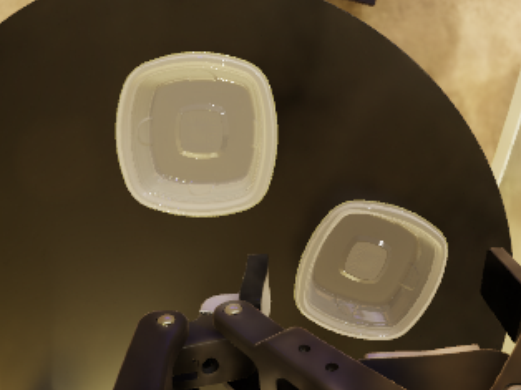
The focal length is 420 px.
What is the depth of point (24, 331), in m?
0.55
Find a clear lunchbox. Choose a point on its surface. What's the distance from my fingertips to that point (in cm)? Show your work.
Where the fingertips would meet: at (373, 261), depth: about 17.2 cm
Clear lunchbox: at (155, 103), depth: about 46.5 cm
Ahead = object depth - fingertip depth = 46.5 - 17.2 = 29.3 cm
Right of the fingertips: about -20.4 cm
Down from the fingertips: about -14.2 cm
Distance = sqrt(ahead^2 + right^2 + down^2) = sqrt(29.3^2 + (-20.4)^2 + (-14.2)^2) = 38.4 cm
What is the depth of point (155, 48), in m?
0.45
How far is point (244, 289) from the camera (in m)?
0.13
